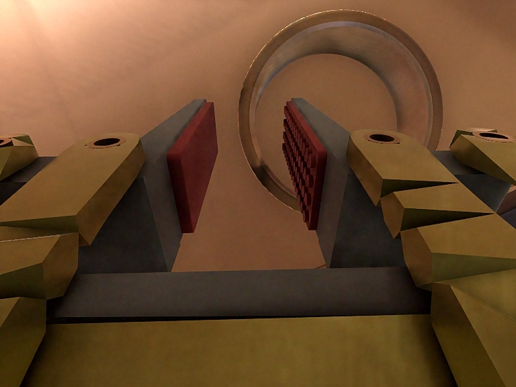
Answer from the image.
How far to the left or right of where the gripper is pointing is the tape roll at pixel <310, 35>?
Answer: Right: 2.6 centimeters
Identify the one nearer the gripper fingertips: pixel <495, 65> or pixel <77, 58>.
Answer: Pixel <77, 58>
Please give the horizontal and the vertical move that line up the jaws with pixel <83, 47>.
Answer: Left: 8.1 centimeters / up: 2.9 centimeters
